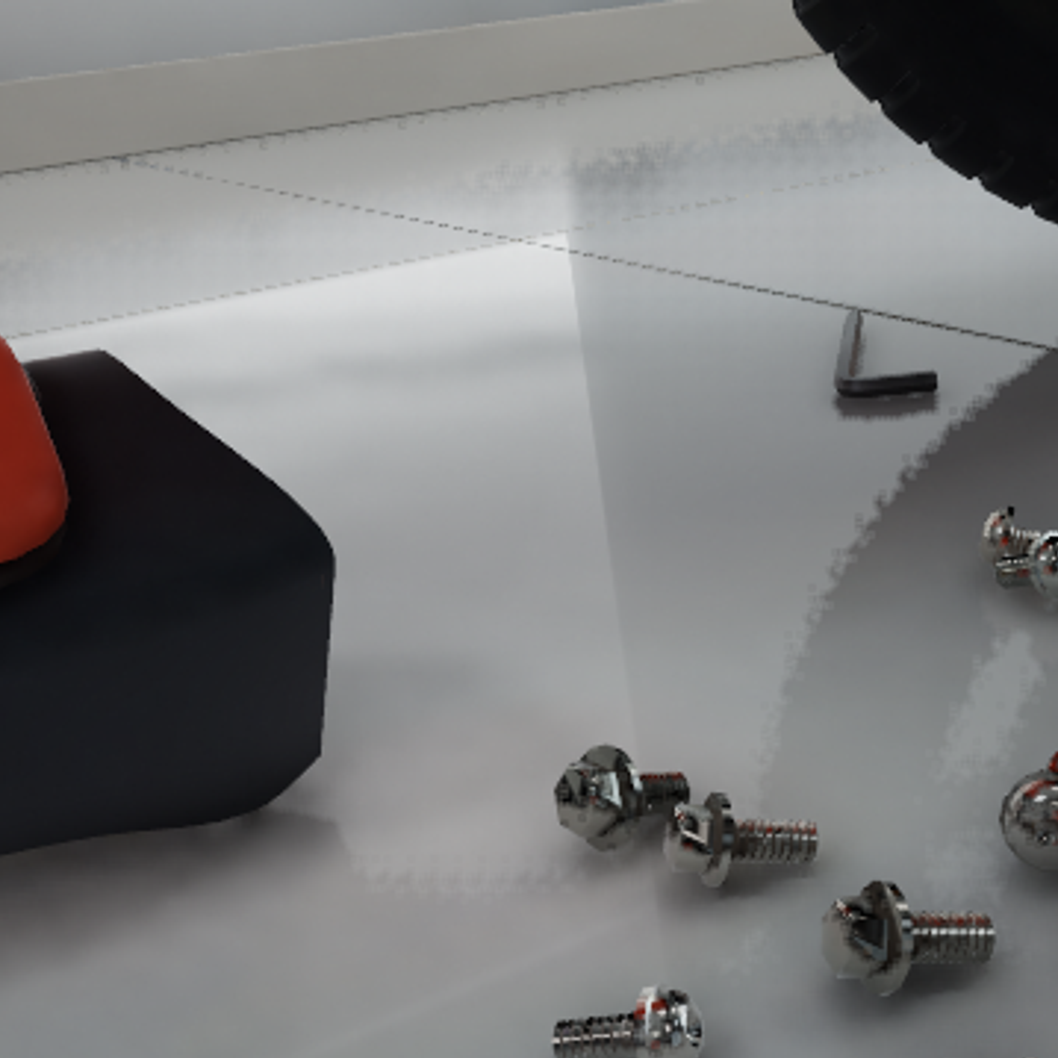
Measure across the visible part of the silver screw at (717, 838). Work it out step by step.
Actual size ~ 1.7 cm
Opposite edges: (663, 851), (795, 821)
Size in the image = sqrt((795 - 663)**2 + (851 - 821)**2) = 135 px
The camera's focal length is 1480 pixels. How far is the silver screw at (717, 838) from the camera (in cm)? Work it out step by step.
Depth = focal length * actual size / size in the image = 1480 * 1.7 / 135 = 18.6 cm
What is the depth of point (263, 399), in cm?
45.4
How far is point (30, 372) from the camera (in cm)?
19.4
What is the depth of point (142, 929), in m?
0.191
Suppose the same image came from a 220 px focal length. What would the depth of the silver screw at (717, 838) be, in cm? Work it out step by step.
Depth = focal length * actual size / size in the image = 220 * 1.7 / 135 = 2.8 cm
